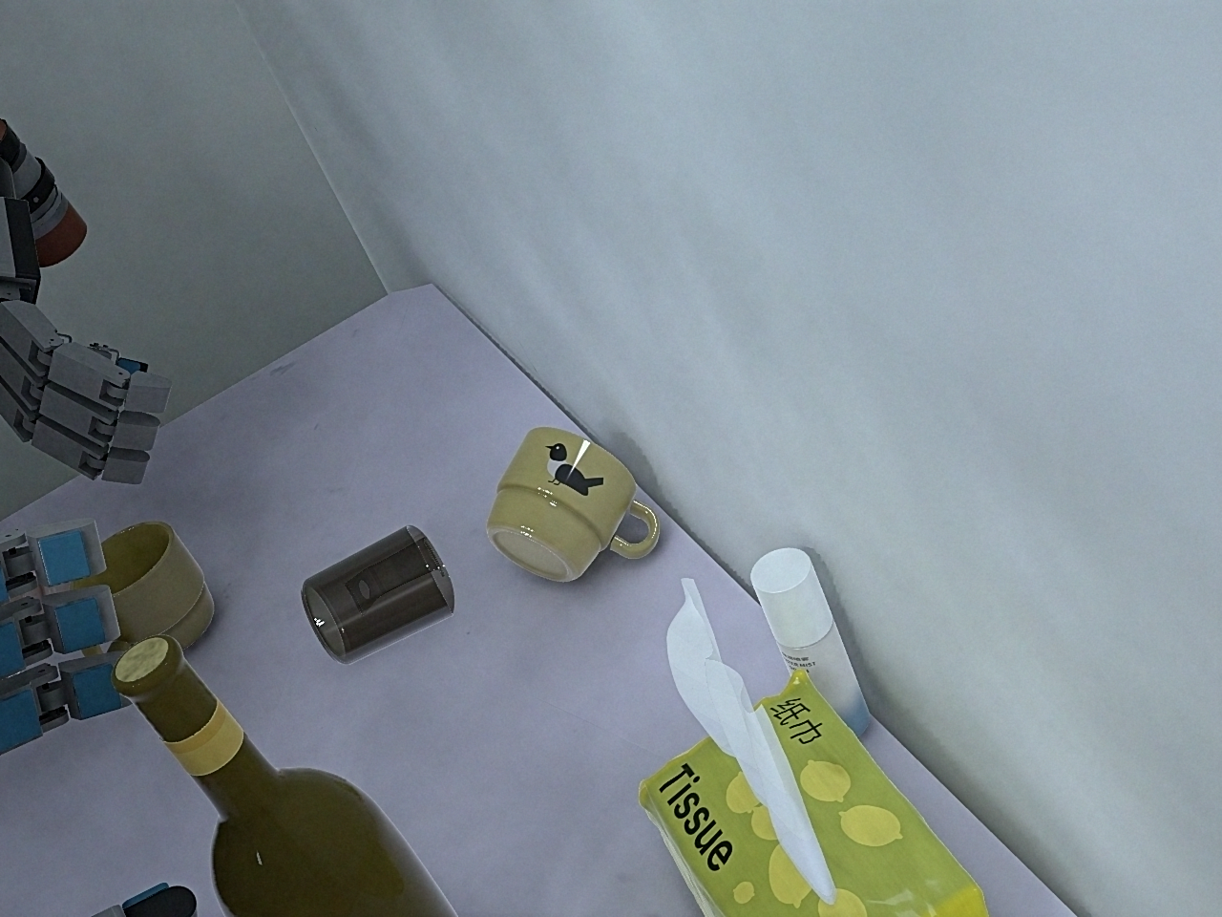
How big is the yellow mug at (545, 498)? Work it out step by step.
Physical size ~ 8.2 cm
Opposite edges: (503, 475), (612, 534)
Size in the image = sqrt((612 - 503)**2 + (534 - 475)**2) = 124 px
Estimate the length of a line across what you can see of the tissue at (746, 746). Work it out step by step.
Physical size ~ 14.0 cm
Opposite edges: (675, 616), (833, 904)
Size in the image = sqrt((833 - 675)**2 + (904 - 616)**2) = 328 px
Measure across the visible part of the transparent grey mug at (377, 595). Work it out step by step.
Physical size ~ 6.6 cm
Opposite edges: (356, 552), (400, 640)
Size in the image = sqrt((400 - 356)**2 + (640 - 552)**2) = 98 px
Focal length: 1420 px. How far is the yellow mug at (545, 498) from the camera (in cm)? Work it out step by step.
Distance from the camera = focal length * physical size / size in the image = 1420 * 8.2 / 124 = 93.9 cm
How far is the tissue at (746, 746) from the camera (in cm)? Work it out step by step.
Distance from the camera = focal length * physical size / size in the image = 1420 * 14.0 / 328 = 60.6 cm
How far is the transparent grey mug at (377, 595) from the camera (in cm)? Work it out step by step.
Distance from the camera = focal length * physical size / size in the image = 1420 * 6.6 / 98 = 95.6 cm
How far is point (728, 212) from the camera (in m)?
0.566
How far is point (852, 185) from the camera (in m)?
0.454
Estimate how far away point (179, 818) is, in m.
0.919
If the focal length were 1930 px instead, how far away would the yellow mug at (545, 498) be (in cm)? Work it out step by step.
Distance from the camera = focal length * physical size / size in the image = 1930 * 8.2 / 124 = 127.6 cm
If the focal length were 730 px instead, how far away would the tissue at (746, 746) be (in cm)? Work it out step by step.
Distance from the camera = focal length * physical size / size in the image = 730 * 14.0 / 328 = 31.2 cm
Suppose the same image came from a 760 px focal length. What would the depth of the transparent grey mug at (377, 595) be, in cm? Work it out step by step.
Distance from the camera = focal length * physical size / size in the image = 760 * 6.6 / 98 = 51.2 cm
